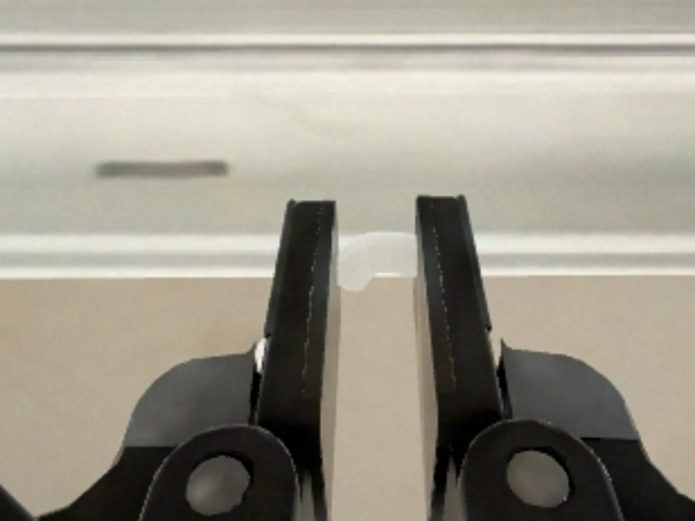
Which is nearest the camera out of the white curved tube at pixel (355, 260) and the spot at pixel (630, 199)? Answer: Looks like the white curved tube at pixel (355, 260).
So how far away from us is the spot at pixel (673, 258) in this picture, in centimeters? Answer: 12.1 cm from the camera.
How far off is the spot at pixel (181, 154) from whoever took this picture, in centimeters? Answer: 13.6 cm.
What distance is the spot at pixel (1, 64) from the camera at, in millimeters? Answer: It's about 99 mm away.
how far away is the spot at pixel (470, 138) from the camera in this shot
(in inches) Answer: I'd say 5.1 in.
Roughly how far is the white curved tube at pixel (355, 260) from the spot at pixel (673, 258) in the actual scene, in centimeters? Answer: The distance is about 7.3 cm.
